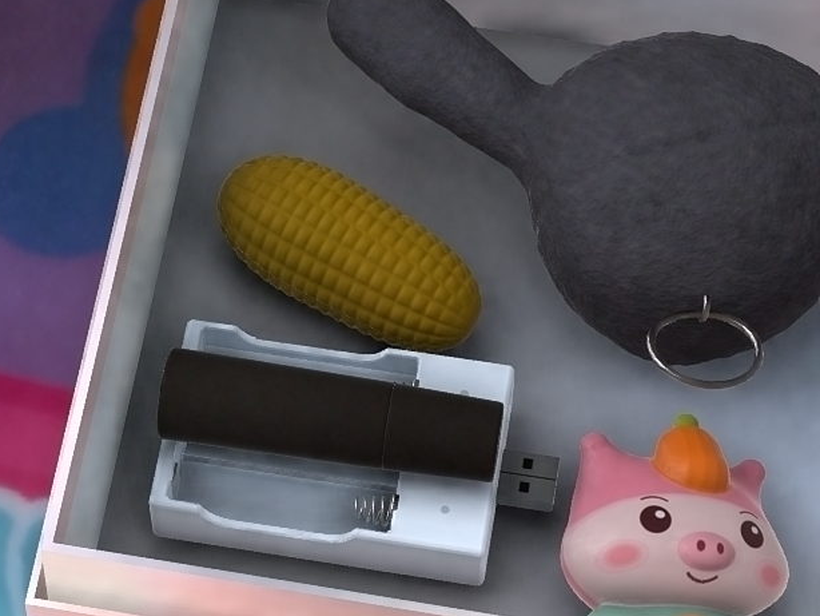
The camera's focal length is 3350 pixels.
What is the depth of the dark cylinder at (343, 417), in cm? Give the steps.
Actual size ~ 7.5 cm
Edges: (160, 391), (499, 440)
Size in the image = sqrt((499 - 160)**2 + (440 - 391)**2) = 343 px
Depth = focal length * actual size / size in the image = 3350 * 7.5 / 343 = 73.3 cm
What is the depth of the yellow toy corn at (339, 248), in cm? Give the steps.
Actual size ~ 6.7 cm
Edges: (225, 180), (473, 329)
Size in the image = sqrt((473 - 225)**2 + (329 - 180)**2) = 289 px
Depth = focal length * actual size / size in the image = 3350 * 6.7 / 289 = 77.7 cm
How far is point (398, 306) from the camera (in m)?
0.76
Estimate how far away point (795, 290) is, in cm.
73.3
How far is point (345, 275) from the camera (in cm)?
76.4
